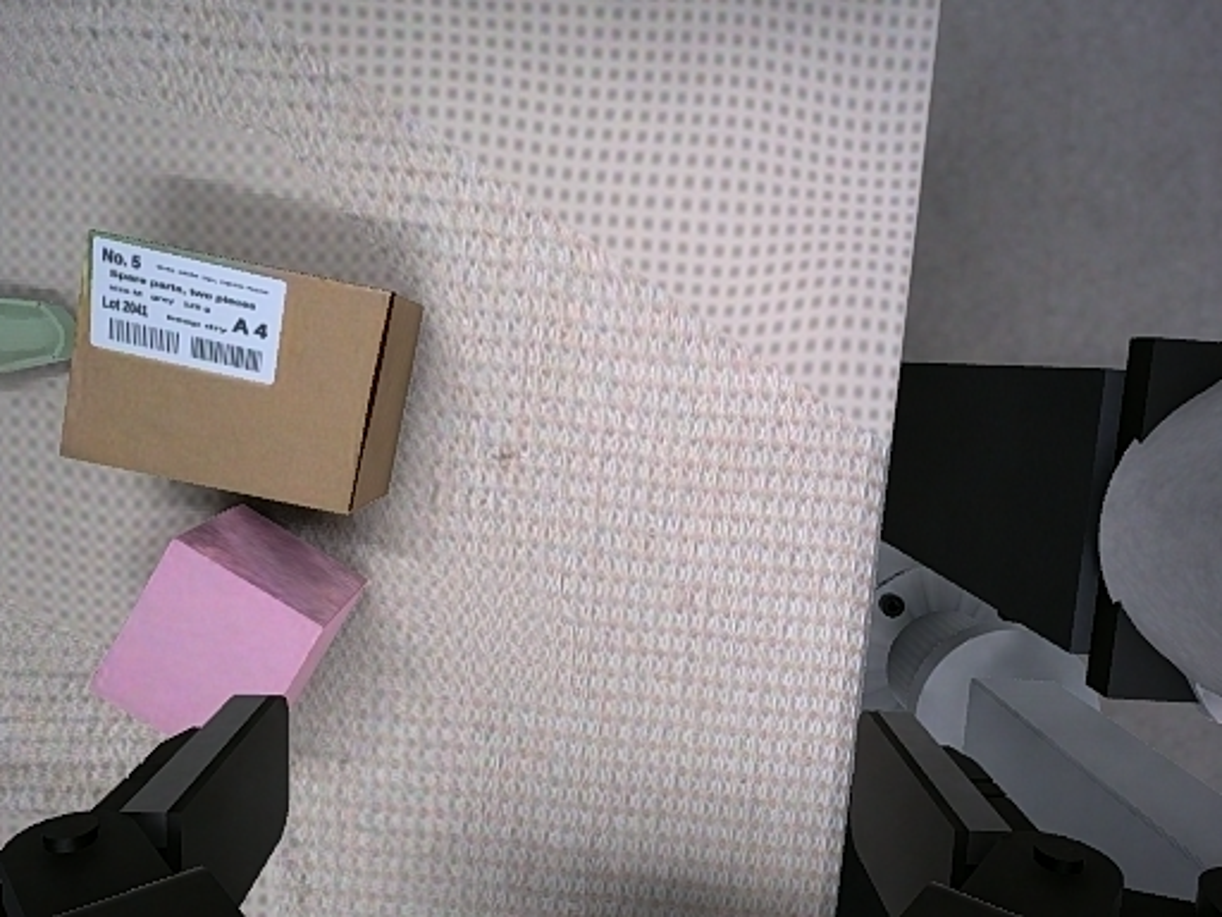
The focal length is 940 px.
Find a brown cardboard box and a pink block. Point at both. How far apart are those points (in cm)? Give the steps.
Brown cardboard box: at (256, 364), depth ≈ 36.7 cm
Pink block: at (175, 665), depth ≈ 36.9 cm
Offset in the image plane ≈ 12.3 cm
Depth offset = 36.9 − 36.7 = 0.2 cm
Distance = √(offset in the image plane² + depth offset²) = √(12.3² + 0.2²) = 12.3 cm
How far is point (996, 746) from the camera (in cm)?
77.9
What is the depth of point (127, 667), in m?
0.37
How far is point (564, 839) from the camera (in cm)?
45.8
